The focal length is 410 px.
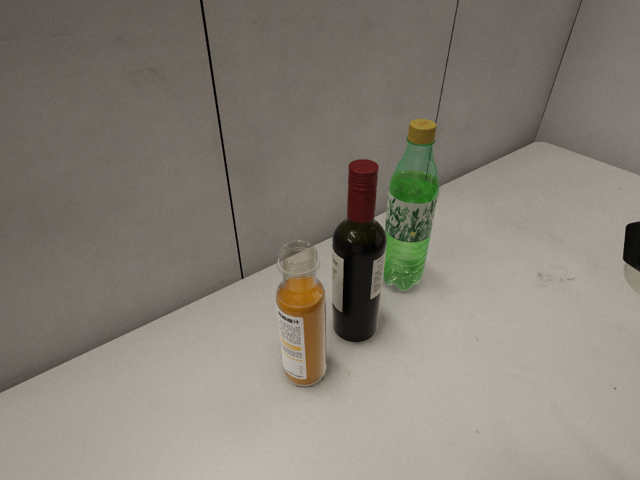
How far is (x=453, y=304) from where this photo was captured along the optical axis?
1.890ft

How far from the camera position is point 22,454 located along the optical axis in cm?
42.1

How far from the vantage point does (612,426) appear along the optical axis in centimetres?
43.4

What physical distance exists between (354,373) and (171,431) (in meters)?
0.211

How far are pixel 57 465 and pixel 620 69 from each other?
1100 mm

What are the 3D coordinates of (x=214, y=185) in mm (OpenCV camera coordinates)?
(-132, -67, 518)

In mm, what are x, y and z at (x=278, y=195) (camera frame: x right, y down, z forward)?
(-59, -63, 589)

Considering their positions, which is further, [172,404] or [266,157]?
[266,157]

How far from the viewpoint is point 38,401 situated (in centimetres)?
46.8

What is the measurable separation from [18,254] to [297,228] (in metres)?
0.354

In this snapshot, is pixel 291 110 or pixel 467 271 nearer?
pixel 291 110

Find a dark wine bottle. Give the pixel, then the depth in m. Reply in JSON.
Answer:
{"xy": [362, 259], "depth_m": 0.440}

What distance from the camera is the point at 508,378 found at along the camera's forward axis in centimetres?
48.3

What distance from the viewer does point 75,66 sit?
1.219ft

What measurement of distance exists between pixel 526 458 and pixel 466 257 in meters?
0.314

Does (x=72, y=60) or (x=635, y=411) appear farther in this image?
(x=635, y=411)

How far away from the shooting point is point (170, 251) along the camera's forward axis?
0.527m

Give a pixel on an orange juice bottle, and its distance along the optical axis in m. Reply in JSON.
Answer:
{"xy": [301, 320], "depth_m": 0.406}

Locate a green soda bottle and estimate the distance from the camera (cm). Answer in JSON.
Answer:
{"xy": [414, 228], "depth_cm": 52.0}

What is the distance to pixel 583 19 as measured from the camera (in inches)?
33.03
